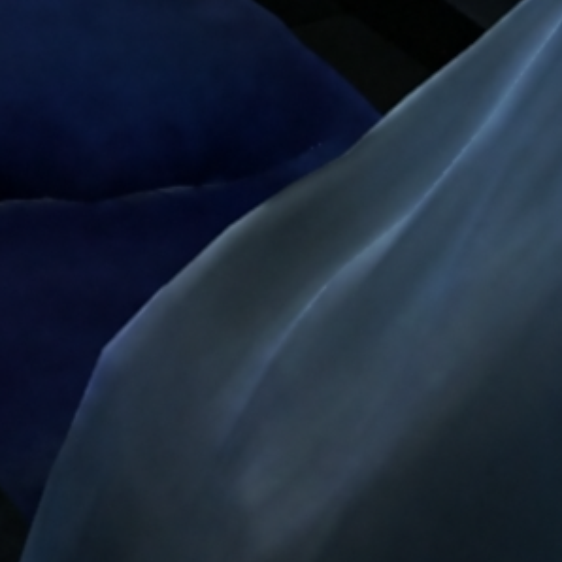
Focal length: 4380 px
farthest of pixel (x=408, y=23) and pixel (x=102, y=510): Pixel (x=408, y=23)
pixel (x=415, y=506)–pixel (x=408, y=23) distance: 0.386 m
nearer item, pixel (x=427, y=136) vs pixel (x=415, y=506): Pixel (x=415, y=506)
